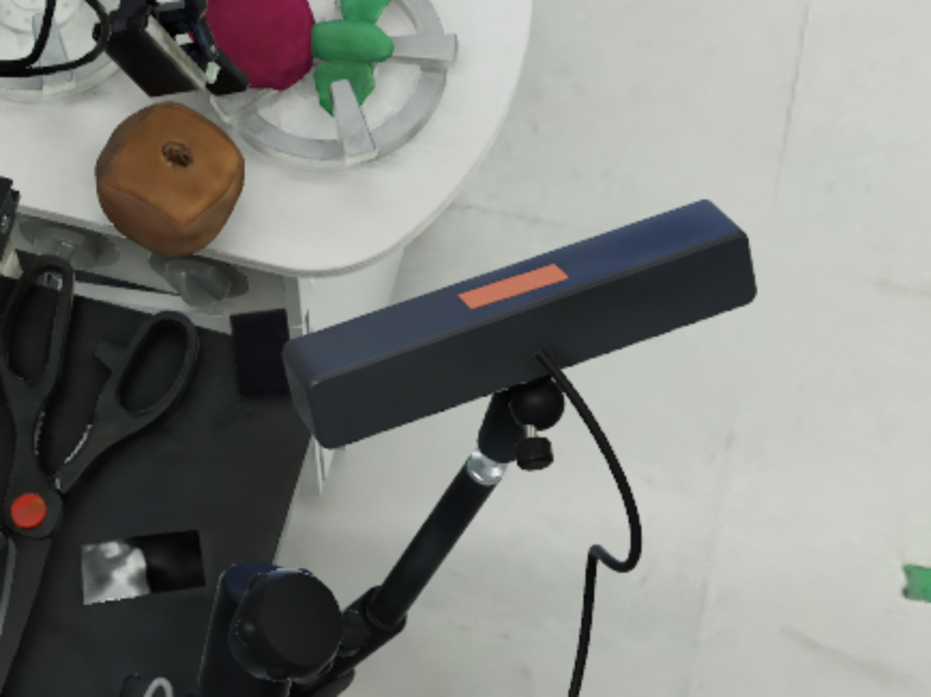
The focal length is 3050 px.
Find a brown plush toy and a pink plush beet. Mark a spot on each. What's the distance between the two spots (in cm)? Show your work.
Brown plush toy: at (181, 185), depth ≈ 159.6 cm
Pink plush beet: at (282, 31), depth ≈ 164.1 cm
Difference in the image plane ≈ 9.7 cm
Depth difference = 164.1 - 159.6 = 4.5 cm
Distance = √(difference in the image plane² + depth difference²) = √(9.7² + 4.5²) = 10.7 cm
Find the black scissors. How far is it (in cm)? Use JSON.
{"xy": [20, 562], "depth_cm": 129.7}
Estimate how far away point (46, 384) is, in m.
1.33
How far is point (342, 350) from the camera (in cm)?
104.7
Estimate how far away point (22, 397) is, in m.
1.33
